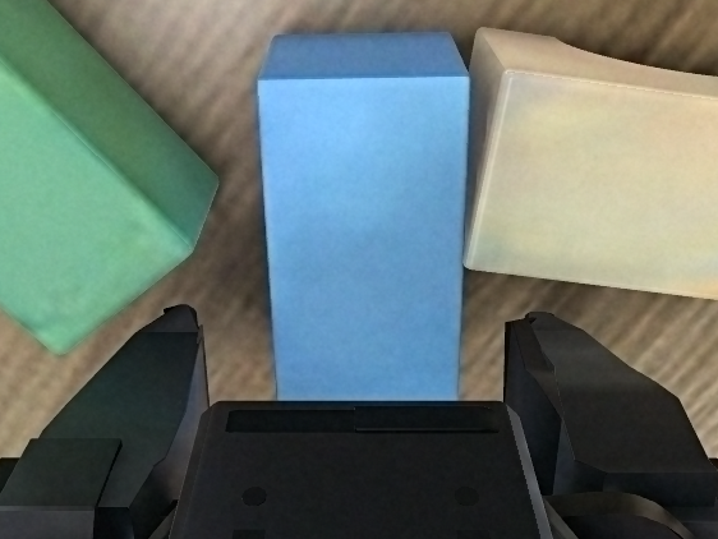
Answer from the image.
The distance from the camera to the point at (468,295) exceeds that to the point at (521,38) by 26 millimetres.
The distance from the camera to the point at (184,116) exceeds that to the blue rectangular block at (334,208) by 23 millimetres.
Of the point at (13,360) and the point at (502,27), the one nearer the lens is the point at (502,27).
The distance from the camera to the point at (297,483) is 69 millimetres.
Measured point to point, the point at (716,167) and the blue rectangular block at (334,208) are 53 millimetres apart.
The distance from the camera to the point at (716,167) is 123 millimetres.
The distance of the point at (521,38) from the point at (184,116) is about 56 millimetres.
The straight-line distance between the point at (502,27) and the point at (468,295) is 48 millimetres.
